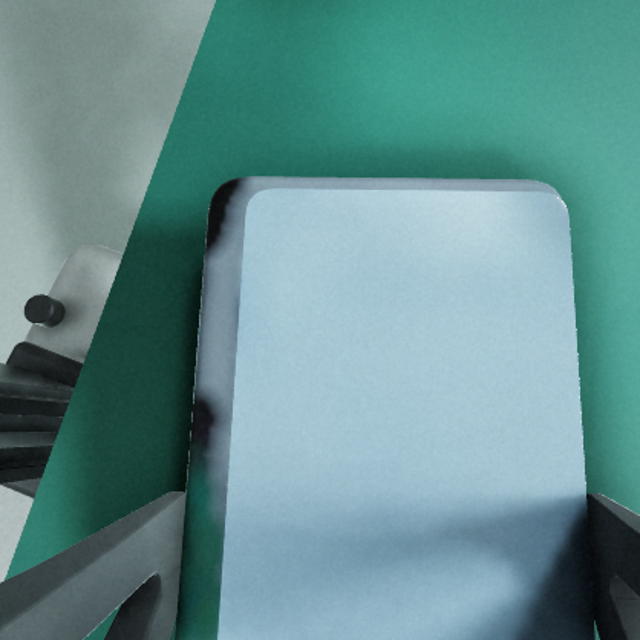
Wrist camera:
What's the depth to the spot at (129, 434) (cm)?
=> roughly 12.8 cm
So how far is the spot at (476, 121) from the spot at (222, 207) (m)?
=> roughly 0.071 m
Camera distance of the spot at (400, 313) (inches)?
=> roughly 4.1 in
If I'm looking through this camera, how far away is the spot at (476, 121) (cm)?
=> roughly 13.4 cm
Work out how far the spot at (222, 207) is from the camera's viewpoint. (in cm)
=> roughly 11.4 cm
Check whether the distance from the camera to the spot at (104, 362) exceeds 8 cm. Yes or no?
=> yes
